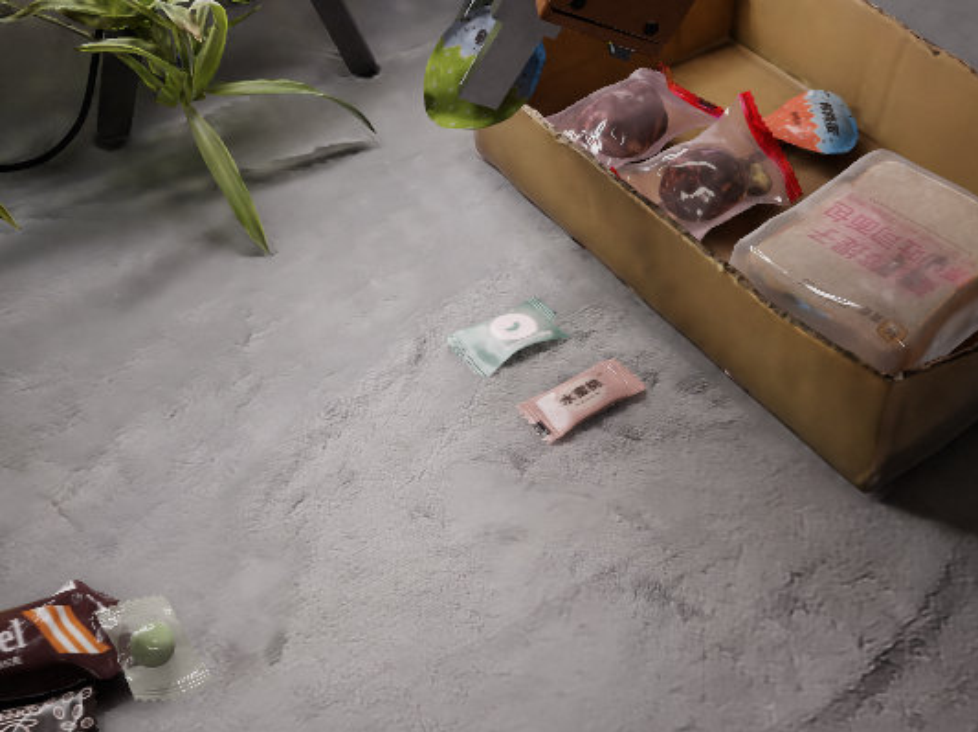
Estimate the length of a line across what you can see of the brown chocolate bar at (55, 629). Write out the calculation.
True size ≈ 3.1 cm
Endpoints: (51, 596), (64, 687)
Size in pixels = √((64 - 51)² + (687 - 596)²) = 92 px
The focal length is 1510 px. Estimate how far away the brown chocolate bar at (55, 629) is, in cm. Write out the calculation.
Distance from the camera = focal length · true size / size in pixels = 1510 · 3.1 / 92 = 50.9 cm
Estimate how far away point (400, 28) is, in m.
0.781
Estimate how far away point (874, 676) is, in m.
0.525
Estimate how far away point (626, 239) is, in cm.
62.6
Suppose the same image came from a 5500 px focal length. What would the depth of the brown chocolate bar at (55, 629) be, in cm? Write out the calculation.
Distance from the camera = focal length · true size / size in pixels = 5500 · 3.1 / 92 = 185.3 cm
